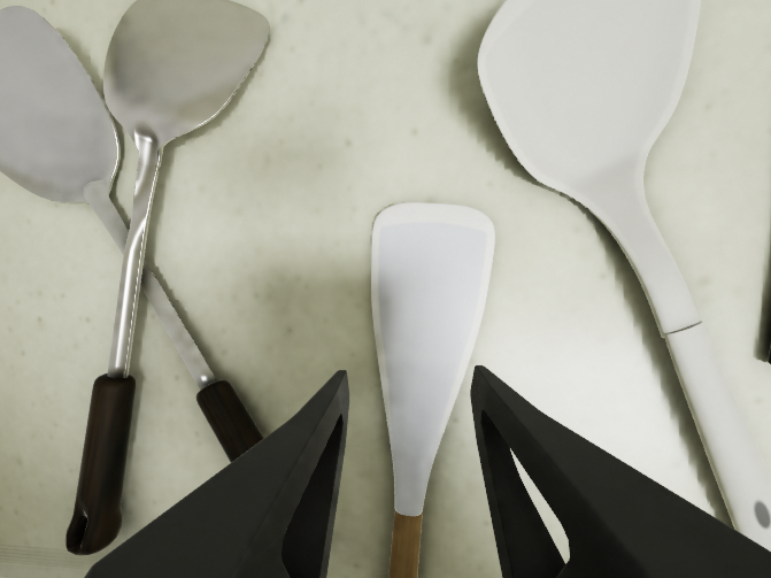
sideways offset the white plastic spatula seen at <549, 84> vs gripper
6.7 centimetres to the right
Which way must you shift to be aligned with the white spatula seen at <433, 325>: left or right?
right
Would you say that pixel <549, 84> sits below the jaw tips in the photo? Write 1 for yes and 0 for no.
0
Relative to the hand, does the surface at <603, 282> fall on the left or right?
right
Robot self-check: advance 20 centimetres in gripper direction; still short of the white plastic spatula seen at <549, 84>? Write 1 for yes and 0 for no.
0
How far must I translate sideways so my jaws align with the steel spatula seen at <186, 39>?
12.7 centimetres to the left
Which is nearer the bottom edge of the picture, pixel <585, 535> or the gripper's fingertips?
pixel <585, 535>
